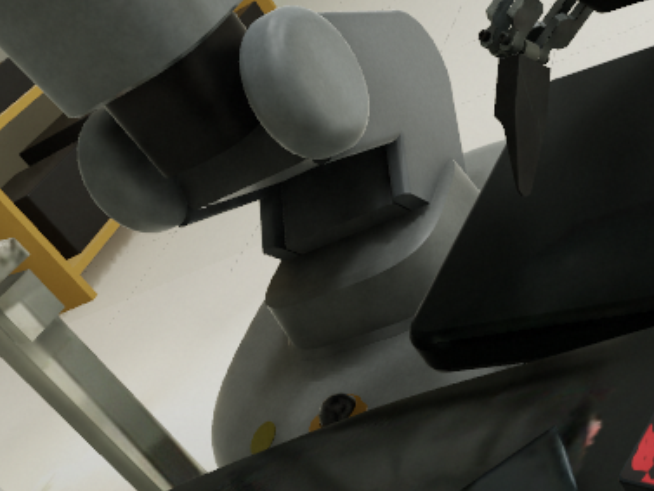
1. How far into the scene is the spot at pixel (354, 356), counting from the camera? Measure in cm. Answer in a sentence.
The spot at pixel (354, 356) is at a depth of 96.7 centimetres.
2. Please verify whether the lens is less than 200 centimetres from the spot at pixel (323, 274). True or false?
true
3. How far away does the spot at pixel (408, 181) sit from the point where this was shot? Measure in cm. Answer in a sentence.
From the lens, the spot at pixel (408, 181) is about 94.5 centimetres away.
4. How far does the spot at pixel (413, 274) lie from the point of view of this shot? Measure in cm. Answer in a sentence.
The distance between the camera and the spot at pixel (413, 274) comes out to 92.1 centimetres.
